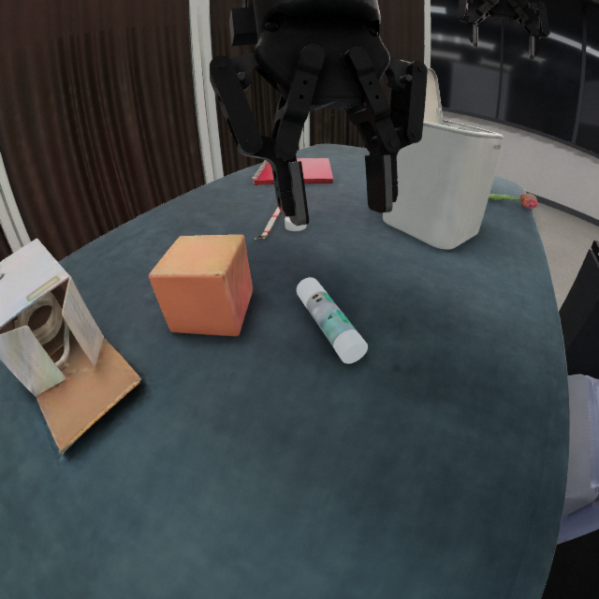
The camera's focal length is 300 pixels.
1. What's the distance to point <210, 40> from the camera position? Write numbers in words.
Fifty-six centimetres.
2. What's the distance to point <463, 361> from the camera position? Write numbers in words.
Twenty-three centimetres.
3. What's the distance to point <315, 454> from the camera position? Write numbers in words.
Eighteen centimetres.
4. What's the distance to point <381, 131> from the camera position? Write numbers in words.
Sixteen centimetres.
5. What's the distance to point <124, 352> from the camera position? Write numbers in words.
Twenty-five centimetres.
6. What's the distance to point <269, 266> from the camera position? Write numbers in words.
Thirty-five centimetres.
